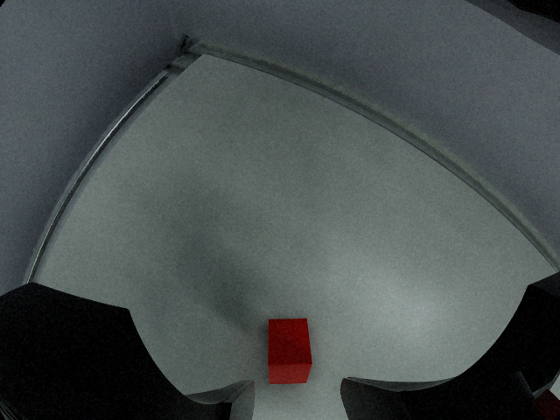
With respect to the fingers, the point at (224,80) is located on the left.
Along the gripper's pointing direction, the point at (411,158) lies ahead of the fingertips by 10.4cm.
In the wrist camera view, aligning the jaws with the point at (411,158) takes a move of 10.5cm right and 11.5cm up.
Straight-line range from the fingertips to the point at (226,272): 8.4cm.
In the end effector frame, the vertical misalignment between the approach axis and the point at (224,80) is 19.3cm up.
The along-axis distance from the fingertips to the point at (224,80) works out to 13.8cm.
